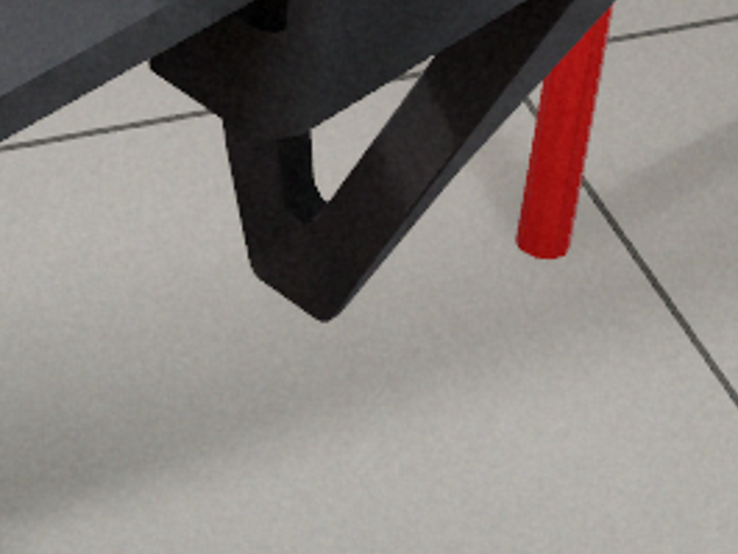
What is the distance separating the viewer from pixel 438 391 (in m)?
1.753

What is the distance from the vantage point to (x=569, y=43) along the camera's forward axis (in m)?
0.392

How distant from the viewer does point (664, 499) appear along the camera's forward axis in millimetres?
1711

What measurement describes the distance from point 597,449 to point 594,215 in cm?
19.6

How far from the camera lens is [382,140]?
40.5 cm

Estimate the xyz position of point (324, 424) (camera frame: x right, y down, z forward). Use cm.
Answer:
(-2.4, 8.0, 172.2)

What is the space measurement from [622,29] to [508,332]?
0.999 ft

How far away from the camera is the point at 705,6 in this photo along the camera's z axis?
6.718 ft

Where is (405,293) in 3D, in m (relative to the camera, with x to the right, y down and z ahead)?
(0.021, 0.009, 1.809)

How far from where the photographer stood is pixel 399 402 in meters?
1.742

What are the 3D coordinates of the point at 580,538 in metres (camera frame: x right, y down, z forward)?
(0.111, 0.138, 1.682)

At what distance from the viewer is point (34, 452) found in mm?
1681

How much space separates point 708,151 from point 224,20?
1.618 meters

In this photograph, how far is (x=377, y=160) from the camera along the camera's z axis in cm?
40.7

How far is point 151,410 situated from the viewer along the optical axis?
5.625ft
